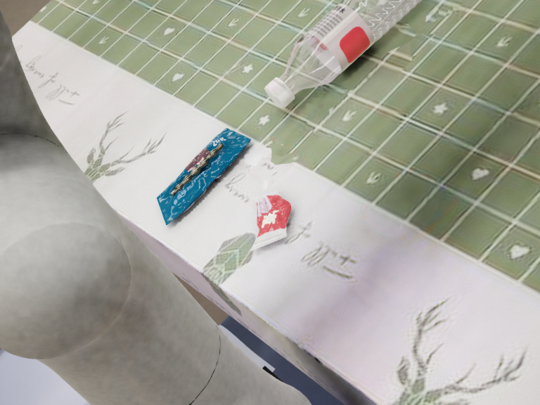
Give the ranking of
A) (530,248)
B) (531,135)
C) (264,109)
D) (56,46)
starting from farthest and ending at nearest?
(56,46) → (264,109) → (531,135) → (530,248)

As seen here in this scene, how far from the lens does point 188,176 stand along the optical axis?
123.5cm

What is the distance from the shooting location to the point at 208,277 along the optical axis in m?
1.148

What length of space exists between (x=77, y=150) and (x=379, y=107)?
0.416 meters

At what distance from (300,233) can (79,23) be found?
2.130ft

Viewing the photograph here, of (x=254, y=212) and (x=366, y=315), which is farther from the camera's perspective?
(x=254, y=212)

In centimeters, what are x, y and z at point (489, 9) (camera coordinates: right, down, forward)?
(23.3, -20.5, 121.3)

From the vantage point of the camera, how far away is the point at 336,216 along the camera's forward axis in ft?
3.666

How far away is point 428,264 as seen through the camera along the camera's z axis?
102.1 centimetres

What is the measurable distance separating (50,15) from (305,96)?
1.898 ft

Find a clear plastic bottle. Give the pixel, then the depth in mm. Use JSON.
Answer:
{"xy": [349, 34], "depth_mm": 1226}

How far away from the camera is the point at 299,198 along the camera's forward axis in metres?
1.160

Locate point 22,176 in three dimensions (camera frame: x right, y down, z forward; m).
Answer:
(-0.147, -0.015, 0.679)

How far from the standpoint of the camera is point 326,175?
3.817 feet

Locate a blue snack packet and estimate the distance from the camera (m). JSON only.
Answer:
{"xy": [191, 193], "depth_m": 1.227}

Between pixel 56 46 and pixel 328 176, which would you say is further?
pixel 56 46

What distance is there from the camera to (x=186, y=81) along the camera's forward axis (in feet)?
4.589

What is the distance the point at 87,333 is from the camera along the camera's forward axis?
674 millimetres

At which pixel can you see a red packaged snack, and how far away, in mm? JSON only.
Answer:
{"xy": [271, 225], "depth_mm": 1133}

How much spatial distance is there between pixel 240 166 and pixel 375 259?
9.53 inches
